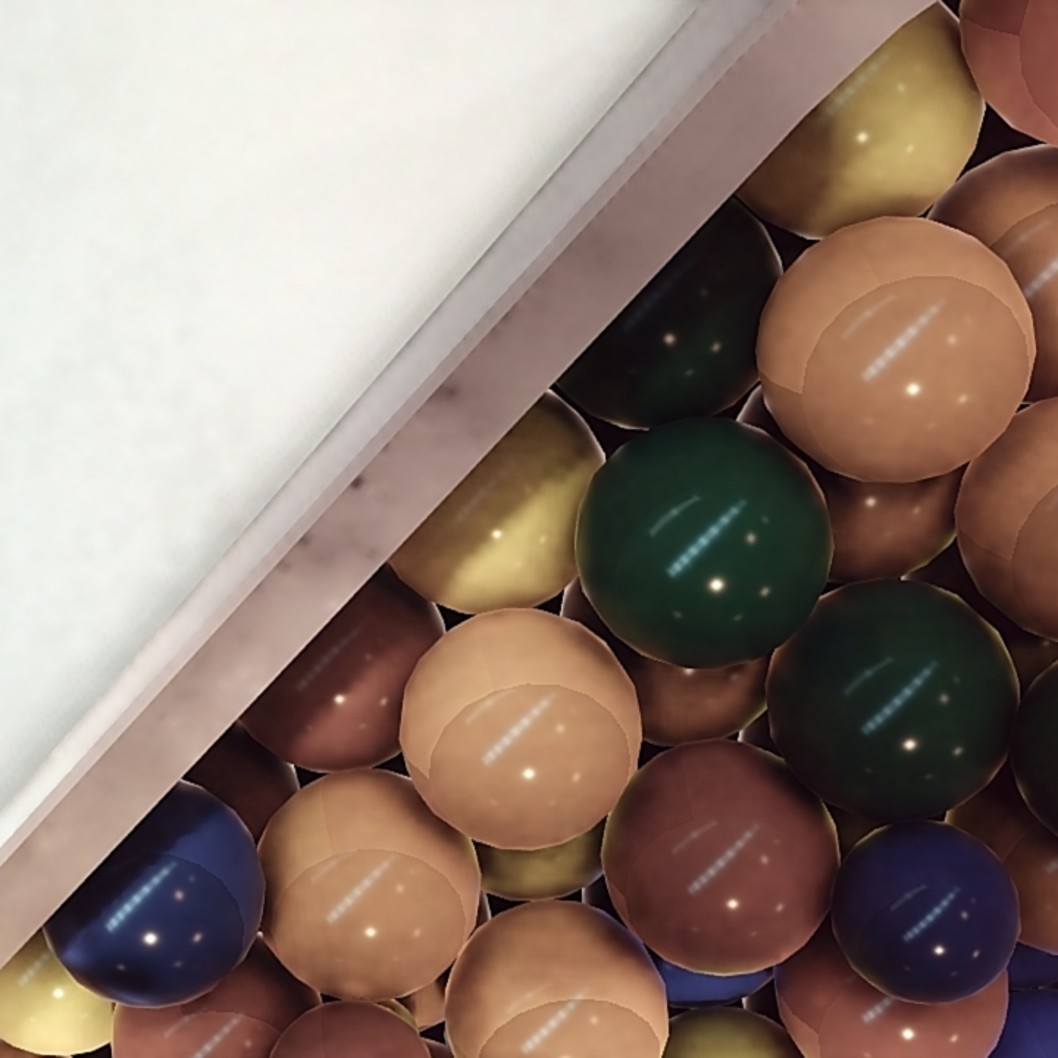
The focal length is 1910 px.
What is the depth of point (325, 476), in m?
0.14
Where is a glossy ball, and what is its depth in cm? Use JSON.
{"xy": [686, 866], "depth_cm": 13.6}
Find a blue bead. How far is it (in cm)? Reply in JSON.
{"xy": [960, 926], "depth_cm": 13.0}
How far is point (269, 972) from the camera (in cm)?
14.8
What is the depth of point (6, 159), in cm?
14.5
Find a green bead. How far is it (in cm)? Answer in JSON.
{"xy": [932, 717], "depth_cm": 12.9}
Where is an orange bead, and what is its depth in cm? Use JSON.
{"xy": [861, 394], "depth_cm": 11.9}
